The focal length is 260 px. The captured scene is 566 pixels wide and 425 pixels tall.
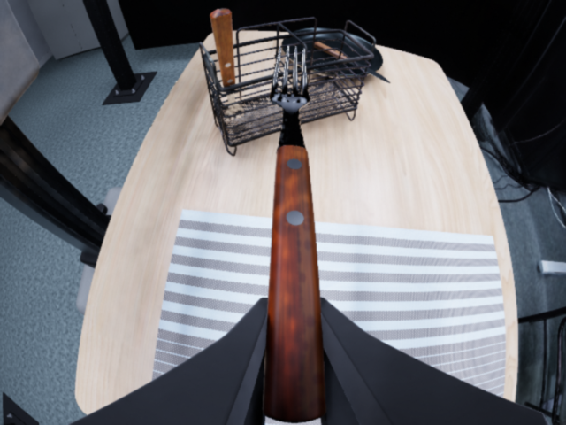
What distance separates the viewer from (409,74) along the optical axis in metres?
0.479

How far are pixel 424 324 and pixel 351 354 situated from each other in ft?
0.938

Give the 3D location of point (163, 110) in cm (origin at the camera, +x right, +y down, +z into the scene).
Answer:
(-20.9, -17.8, 39.9)

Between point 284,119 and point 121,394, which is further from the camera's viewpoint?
point 121,394

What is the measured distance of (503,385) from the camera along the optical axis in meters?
0.210

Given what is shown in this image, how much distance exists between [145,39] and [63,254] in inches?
52.42

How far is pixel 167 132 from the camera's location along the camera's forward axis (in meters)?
0.375

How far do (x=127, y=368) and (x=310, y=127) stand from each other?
413 millimetres

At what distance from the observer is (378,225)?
0.315 meters

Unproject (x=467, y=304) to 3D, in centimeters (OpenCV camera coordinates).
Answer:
(24.0, 11.9, 26.7)

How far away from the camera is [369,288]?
0.278m

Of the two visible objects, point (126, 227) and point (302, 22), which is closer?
point (126, 227)

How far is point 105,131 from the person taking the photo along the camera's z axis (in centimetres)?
117.0

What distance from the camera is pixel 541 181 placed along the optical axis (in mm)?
1017

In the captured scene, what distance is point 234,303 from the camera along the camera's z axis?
0.878 feet

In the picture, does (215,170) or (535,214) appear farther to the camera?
(535,214)

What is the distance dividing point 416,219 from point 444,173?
11.0 cm
